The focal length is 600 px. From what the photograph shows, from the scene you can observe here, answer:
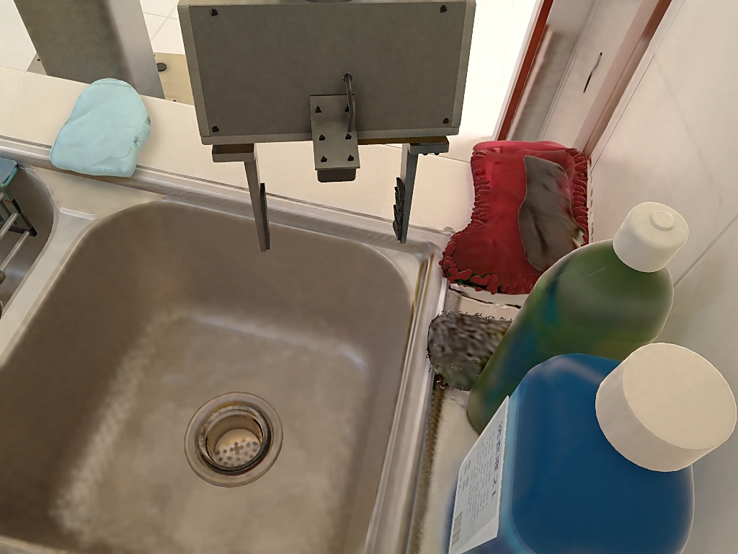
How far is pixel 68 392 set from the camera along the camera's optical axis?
0.621 meters

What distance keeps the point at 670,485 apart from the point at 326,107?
0.882 feet

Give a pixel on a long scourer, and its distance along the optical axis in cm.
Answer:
(460, 362), 51.4 cm

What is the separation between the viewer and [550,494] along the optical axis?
0.268 m

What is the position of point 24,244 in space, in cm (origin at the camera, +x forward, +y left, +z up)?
(75.5, 43.6, 4.1)

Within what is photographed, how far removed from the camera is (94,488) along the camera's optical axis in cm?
63.8

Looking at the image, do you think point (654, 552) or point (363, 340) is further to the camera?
point (363, 340)

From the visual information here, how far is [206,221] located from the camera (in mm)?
647

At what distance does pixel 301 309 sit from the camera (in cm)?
73.3

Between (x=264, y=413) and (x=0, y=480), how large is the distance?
26.9 centimetres

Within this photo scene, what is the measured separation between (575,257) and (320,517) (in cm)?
43.4

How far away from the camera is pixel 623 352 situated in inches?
14.26

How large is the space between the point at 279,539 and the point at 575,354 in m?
0.440

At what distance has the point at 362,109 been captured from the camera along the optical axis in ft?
1.212

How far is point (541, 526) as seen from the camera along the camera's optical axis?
0.272 meters

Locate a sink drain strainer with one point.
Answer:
(233,433)

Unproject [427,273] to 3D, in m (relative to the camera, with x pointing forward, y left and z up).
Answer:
(0.594, -0.058, 0.003)

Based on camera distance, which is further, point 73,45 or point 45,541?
point 73,45

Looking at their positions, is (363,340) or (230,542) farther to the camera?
(363,340)

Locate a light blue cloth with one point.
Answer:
(109, 127)
